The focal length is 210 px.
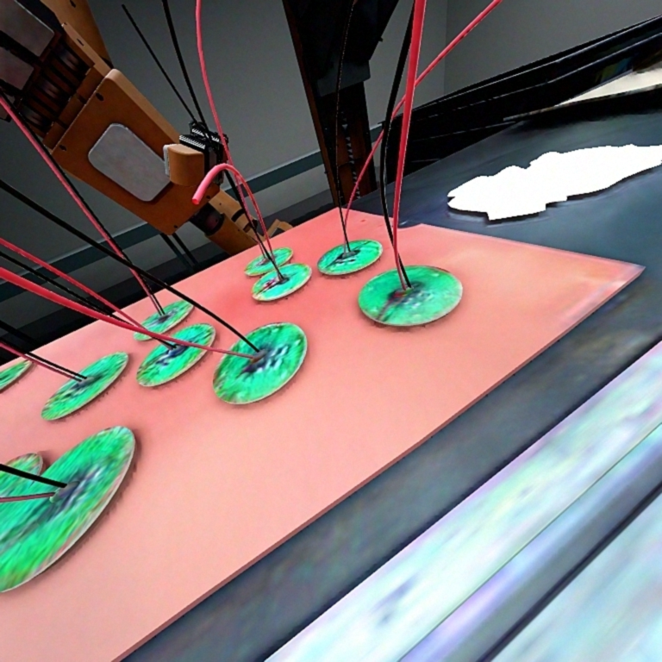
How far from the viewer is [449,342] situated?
10.2 centimetres

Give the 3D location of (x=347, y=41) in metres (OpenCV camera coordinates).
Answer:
(0.037, -0.637, 0.470)

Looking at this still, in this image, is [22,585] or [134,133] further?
[134,133]

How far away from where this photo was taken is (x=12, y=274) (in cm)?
4.1

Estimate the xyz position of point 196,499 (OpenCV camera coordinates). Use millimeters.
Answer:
(-54, 67, 85)

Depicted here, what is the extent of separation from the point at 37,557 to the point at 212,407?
7.4 cm

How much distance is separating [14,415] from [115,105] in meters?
0.302

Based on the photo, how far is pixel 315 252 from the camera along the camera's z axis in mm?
232

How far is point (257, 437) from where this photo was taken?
96mm

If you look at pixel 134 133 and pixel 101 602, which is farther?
pixel 134 133

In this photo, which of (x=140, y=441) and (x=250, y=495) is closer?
(x=250, y=495)

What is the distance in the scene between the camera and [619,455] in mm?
61

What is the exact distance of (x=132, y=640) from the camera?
62 mm

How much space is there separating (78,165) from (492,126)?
2.756 feet

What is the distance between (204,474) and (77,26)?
0.567 meters

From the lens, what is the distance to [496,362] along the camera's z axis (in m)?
0.089

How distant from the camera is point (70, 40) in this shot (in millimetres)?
190
